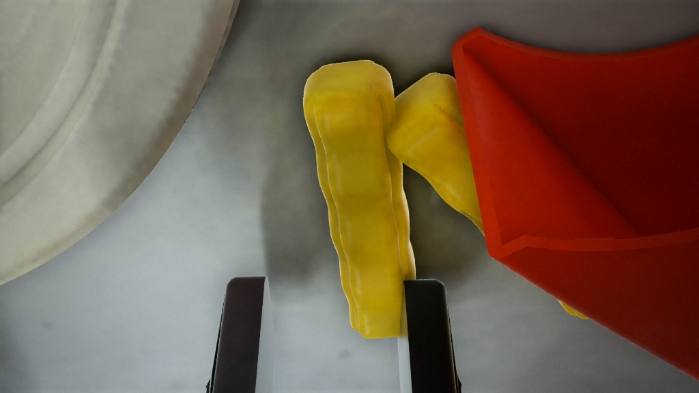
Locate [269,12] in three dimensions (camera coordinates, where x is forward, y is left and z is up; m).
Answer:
(0.112, 0.011, 0.026)

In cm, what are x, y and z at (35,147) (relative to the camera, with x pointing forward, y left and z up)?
(10.7, 4.2, 0.7)

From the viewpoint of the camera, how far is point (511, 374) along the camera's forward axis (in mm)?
167

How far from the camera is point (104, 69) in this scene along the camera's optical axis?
0.310 feet

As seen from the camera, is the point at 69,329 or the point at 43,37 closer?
the point at 43,37

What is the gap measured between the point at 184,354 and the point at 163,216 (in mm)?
39

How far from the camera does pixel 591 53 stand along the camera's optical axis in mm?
115

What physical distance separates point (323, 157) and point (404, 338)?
33mm

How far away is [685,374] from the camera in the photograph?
16.6cm

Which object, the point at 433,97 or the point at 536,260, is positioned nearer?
the point at 536,260

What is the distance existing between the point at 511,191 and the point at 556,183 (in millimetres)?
18

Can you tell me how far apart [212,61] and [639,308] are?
0.202 feet

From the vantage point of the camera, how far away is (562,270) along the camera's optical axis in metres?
0.09

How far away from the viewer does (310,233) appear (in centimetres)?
14.1

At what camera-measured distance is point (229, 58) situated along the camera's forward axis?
117mm

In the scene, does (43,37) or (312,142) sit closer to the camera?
(43,37)

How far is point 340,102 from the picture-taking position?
4.25 inches
